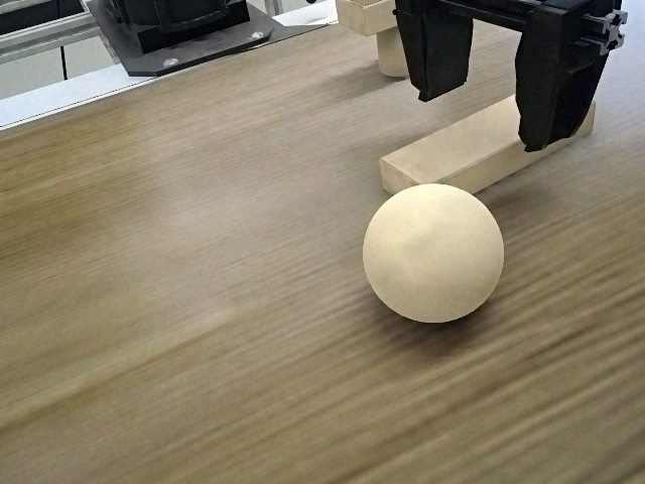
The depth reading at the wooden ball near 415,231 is 7 inches.
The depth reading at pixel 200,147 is 12 inches.
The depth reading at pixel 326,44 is 15 inches.
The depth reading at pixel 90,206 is 11 inches.
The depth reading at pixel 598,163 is 10 inches.
